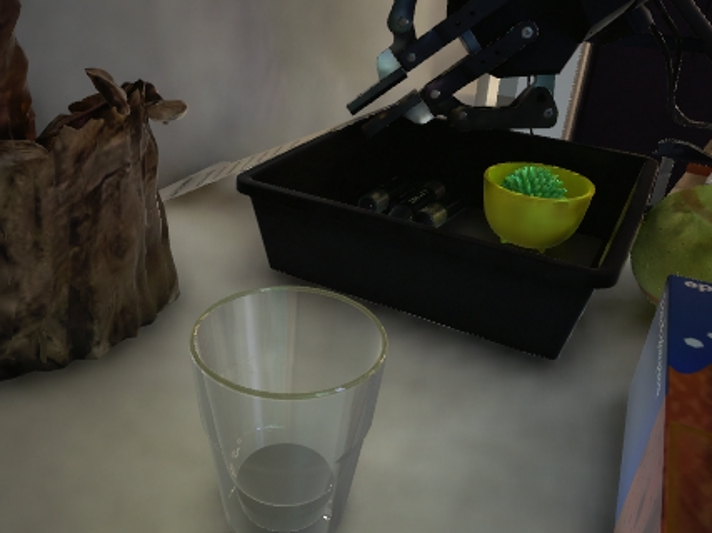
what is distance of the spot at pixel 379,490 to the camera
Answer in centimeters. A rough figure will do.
21
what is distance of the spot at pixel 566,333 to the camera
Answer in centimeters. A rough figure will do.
26
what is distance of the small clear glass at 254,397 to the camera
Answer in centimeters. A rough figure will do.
15
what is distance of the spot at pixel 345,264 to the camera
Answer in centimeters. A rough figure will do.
30
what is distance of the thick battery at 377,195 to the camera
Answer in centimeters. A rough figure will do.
39
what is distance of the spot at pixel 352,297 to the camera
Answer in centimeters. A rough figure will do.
31
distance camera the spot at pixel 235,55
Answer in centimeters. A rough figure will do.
46
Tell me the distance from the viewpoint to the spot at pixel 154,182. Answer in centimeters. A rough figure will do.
26
